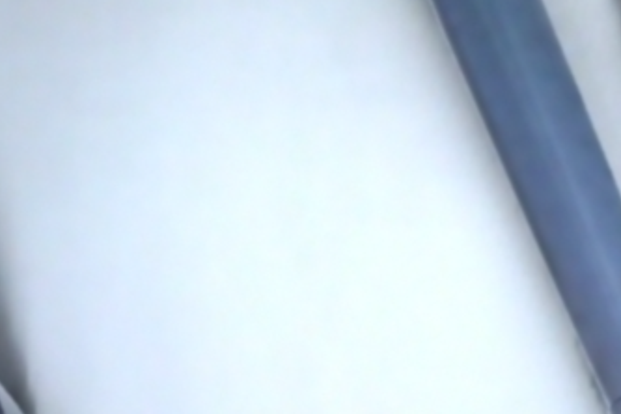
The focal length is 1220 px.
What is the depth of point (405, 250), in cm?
19.4
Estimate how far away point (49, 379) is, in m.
0.185
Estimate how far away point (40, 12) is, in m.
0.205
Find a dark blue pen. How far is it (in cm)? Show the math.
Pixel: (528, 92)
Edges: (511, 187), (602, 150)
Size in pixels = sqrt((602 - 511)^2 + (187 - 150)^2) = 98 px
Physical size ≈ 1.5 cm
Depth = focal length * physical size / size in pixels = 1220 * 1.5 / 98 = 18.7 cm
